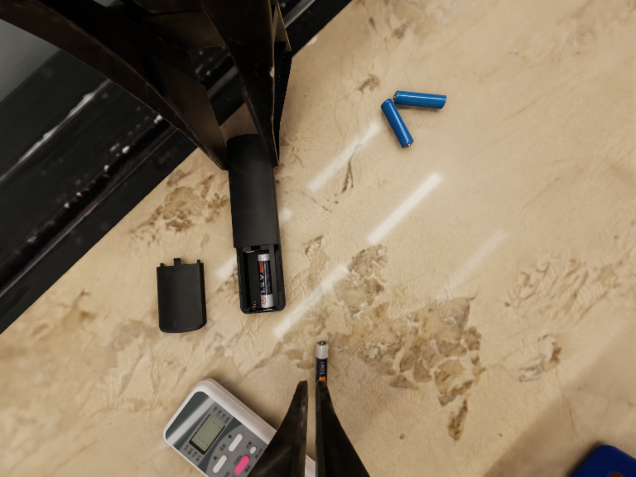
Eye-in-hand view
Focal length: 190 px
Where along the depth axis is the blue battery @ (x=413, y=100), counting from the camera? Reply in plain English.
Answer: Looking through the camera, the blue battery @ (x=413, y=100) is about 170 mm away.
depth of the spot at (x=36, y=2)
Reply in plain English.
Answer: Along the camera's viewing axis, the spot at (x=36, y=2) is 59 mm out.
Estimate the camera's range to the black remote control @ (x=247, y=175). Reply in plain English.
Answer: The depth of the black remote control @ (x=247, y=175) is 161 mm.
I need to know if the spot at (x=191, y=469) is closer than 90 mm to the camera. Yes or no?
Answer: no
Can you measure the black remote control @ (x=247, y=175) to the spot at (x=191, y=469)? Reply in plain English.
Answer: The actual distance between the black remote control @ (x=247, y=175) and the spot at (x=191, y=469) is close to 250 mm.
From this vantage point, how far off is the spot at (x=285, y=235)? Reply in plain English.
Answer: The camera is separated from the spot at (x=285, y=235) by 174 mm.
